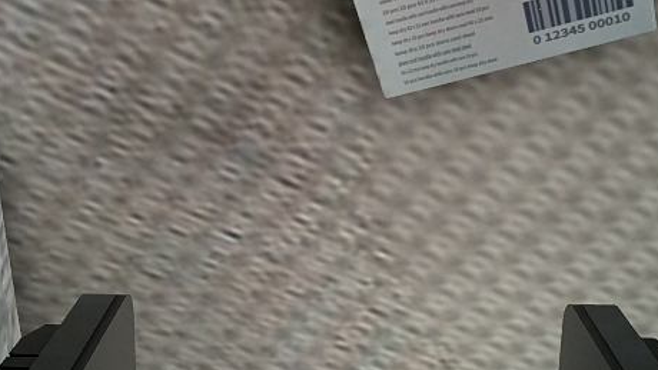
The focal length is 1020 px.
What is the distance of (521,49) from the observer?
0.206 metres

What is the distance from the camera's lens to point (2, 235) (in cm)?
25.1

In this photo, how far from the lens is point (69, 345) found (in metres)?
0.131

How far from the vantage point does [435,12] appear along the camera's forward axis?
0.659 ft

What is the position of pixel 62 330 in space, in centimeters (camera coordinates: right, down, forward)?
(-3.6, 1.9, 13.6)

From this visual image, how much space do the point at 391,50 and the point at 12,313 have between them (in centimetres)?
12.7

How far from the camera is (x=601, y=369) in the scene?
0.132 metres

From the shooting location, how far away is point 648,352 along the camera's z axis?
13.3 cm

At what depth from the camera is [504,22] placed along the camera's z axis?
7.96 inches

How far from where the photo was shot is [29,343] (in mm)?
141

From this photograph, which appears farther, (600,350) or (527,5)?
(527,5)

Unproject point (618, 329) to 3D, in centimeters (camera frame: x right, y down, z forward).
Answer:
(3.9, 2.0, 14.0)

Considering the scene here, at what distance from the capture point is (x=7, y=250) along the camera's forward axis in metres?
0.258

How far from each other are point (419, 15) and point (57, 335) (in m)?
0.101

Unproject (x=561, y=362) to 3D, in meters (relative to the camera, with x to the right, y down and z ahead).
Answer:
(0.035, 0.027, 0.154)

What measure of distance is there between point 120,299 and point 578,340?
65 mm

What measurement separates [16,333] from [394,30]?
13.7 centimetres

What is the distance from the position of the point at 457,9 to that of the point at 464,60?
0.039ft

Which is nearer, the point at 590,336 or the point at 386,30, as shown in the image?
the point at 590,336
